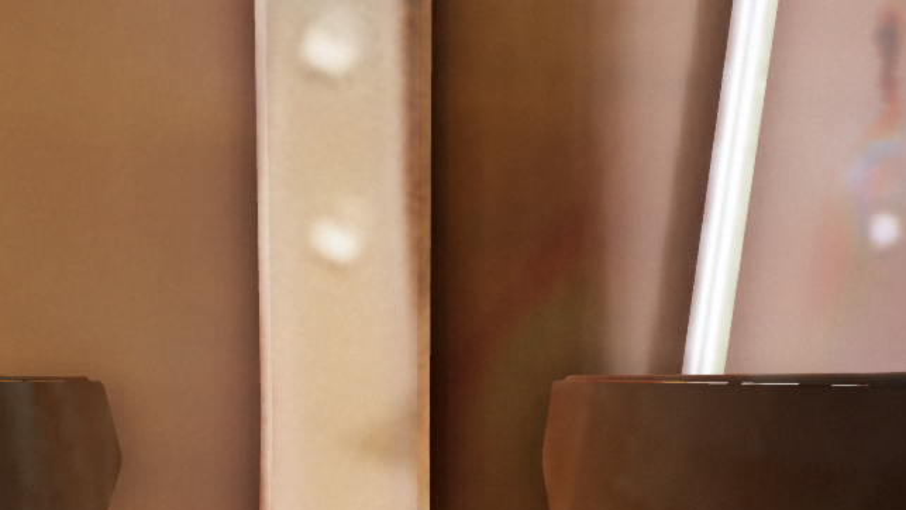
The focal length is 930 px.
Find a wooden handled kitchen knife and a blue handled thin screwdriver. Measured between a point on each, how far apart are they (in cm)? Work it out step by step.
Wooden handled kitchen knife: pixel (319, 451), depth: about 10.9 cm
Blue handled thin screwdriver: pixel (729, 134), depth: about 10.2 cm
Difference in the image plane: about 5.8 cm
Depth difference = 10.9 - 10.2 = 0.7 cm
Straight-line distance = sqrt(difference in the image plane^2 + depth difference^2) = sqrt(5.8^2 + 0.7^2) = 5.8 cm
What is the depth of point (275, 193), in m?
0.104
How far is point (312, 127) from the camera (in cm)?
10.3
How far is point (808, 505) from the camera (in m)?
0.039
